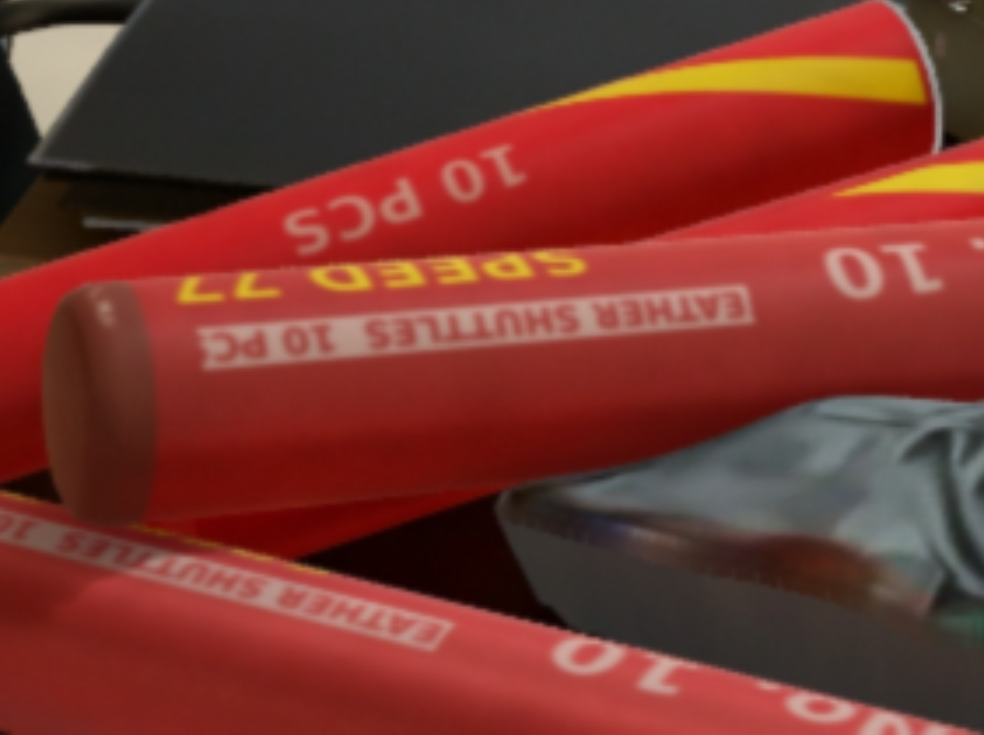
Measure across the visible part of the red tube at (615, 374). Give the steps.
Actual span ≈ 7.2 cm
Opposite edges: (602, 245), (625, 464)
Apparent span = √((625 - 602)² + (464 - 245)²) = 220 px
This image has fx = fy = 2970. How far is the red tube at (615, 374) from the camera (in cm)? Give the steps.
Depth = focal length × actual span / apparent span = 2970 × 7.2 / 220 = 97.2 cm
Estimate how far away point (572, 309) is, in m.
0.948
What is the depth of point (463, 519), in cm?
103.5
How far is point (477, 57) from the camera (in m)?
1.282
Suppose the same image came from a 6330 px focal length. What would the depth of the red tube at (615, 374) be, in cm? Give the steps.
Depth = focal length × actual span / apparent span = 6330 × 7.2 / 220 = 207.2 cm
